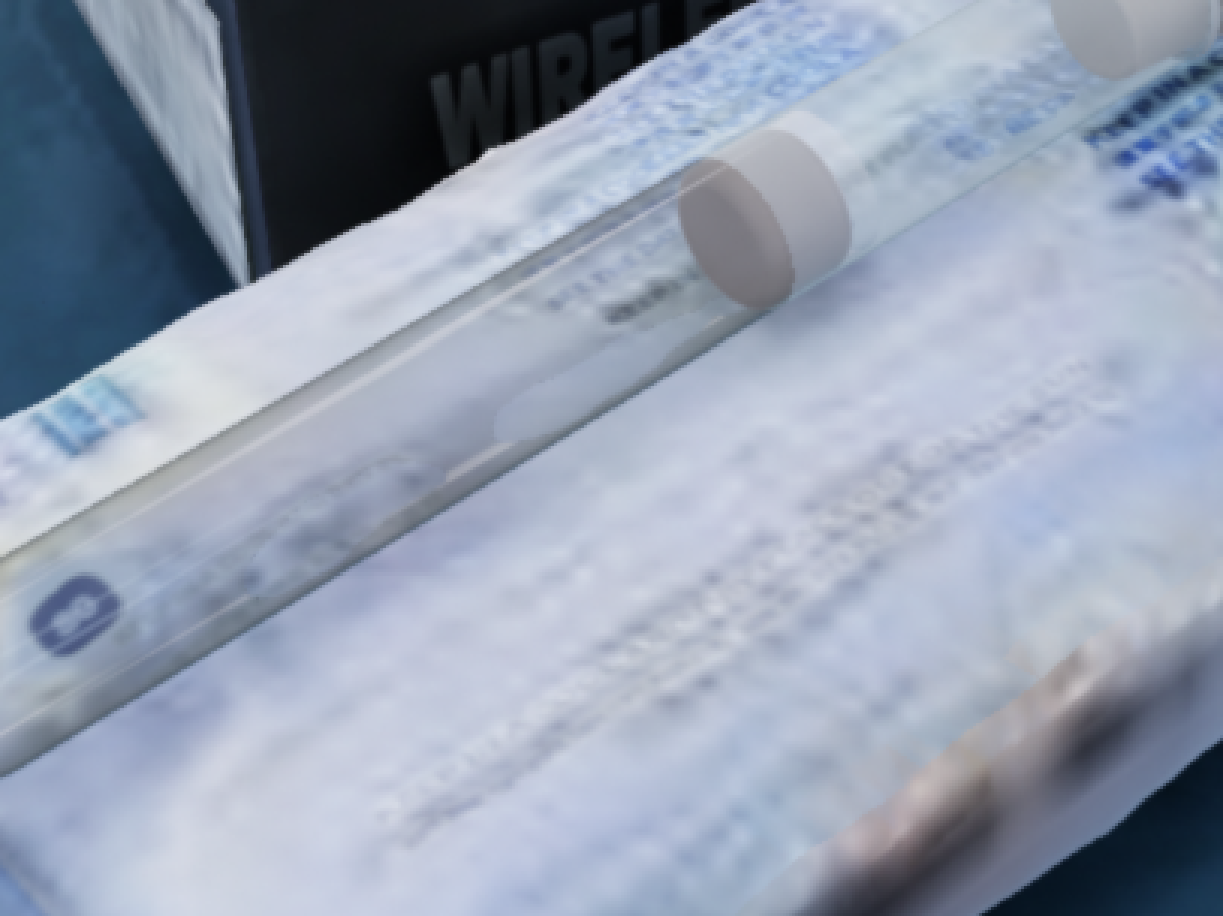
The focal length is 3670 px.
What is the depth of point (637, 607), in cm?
40.0
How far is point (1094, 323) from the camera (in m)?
0.435
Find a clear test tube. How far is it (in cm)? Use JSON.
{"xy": [564, 360], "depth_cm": 40.7}
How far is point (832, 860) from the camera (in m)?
0.390
